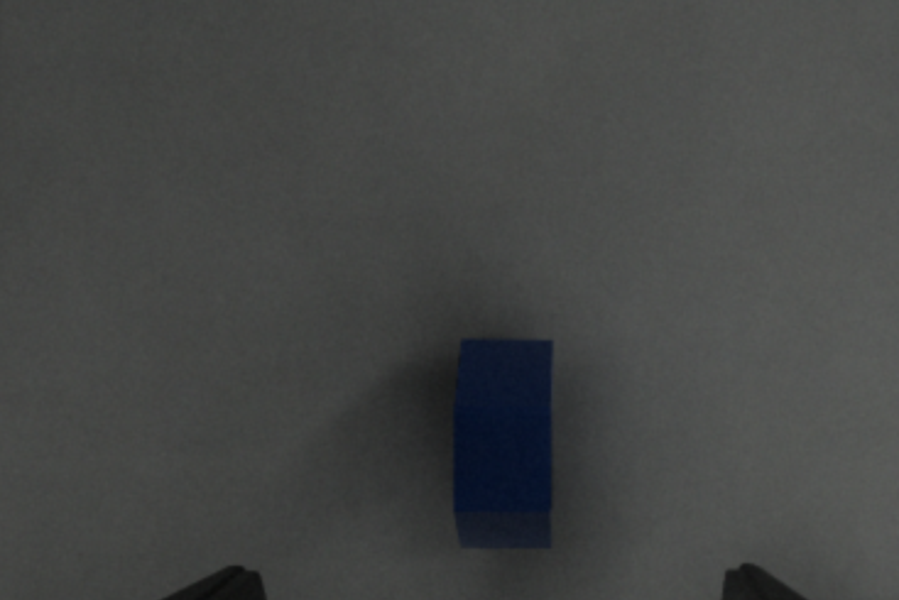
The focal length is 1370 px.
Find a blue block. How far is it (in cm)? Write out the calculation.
Location: (518, 442)
Opposite edges: (503, 338), (503, 548)
Size in the image = 548 - 338 = 210 px
Physical size ≈ 2.1 cm
Distance = focal length · physical size / size in the image = 1370 · 2.1 / 210 = 13.7 cm
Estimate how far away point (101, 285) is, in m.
0.151
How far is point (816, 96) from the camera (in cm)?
15.1
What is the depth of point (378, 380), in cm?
15.1
